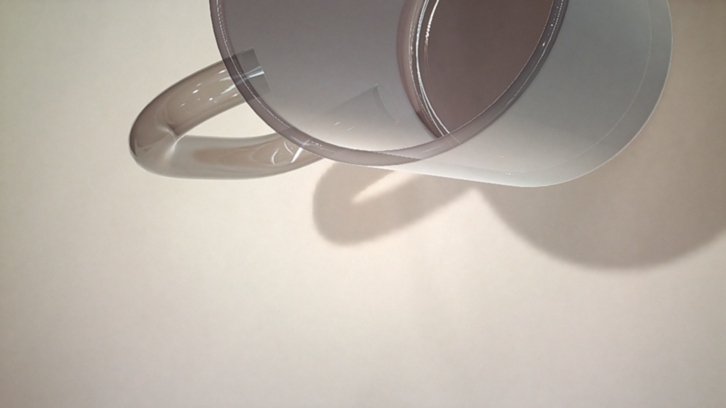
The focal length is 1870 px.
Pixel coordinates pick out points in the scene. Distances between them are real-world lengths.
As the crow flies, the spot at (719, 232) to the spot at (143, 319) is 15.0 centimetres.
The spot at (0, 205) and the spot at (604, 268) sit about 16.7 centimetres from each other.
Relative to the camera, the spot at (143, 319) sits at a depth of 47.9 centimetres.
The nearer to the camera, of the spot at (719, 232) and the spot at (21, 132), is the spot at (719, 232).
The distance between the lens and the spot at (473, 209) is 44.6 centimetres.
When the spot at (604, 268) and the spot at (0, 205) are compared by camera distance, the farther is the spot at (0, 205).
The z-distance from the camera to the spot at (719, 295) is 42.0 centimetres.
